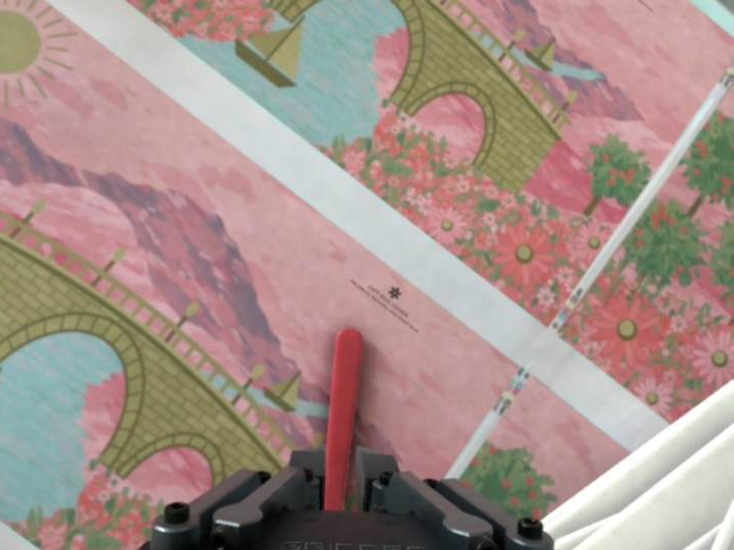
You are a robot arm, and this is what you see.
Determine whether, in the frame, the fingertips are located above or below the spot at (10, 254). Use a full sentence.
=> In the frame, the fingertips are below the spot at (10, 254).
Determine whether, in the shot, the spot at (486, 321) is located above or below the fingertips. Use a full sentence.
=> In the shot, the spot at (486, 321) is above the fingertips.
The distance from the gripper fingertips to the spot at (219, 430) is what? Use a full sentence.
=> The spot at (219, 430) lies roughly 2.6 inches from the fingertips.
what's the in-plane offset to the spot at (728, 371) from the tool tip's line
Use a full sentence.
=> To line the gripper up with the spot at (728, 371), it should move 8.5 inches to the right and 1.0 inches up.
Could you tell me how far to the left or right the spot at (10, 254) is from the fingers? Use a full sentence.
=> Seen from the wrist camera, the spot at (10, 254) is offset from the fingertips by 6.2 inches to the left.
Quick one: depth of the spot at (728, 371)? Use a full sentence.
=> The estimated depth of the spot at (728, 371) from the camera is 11.5 inches.
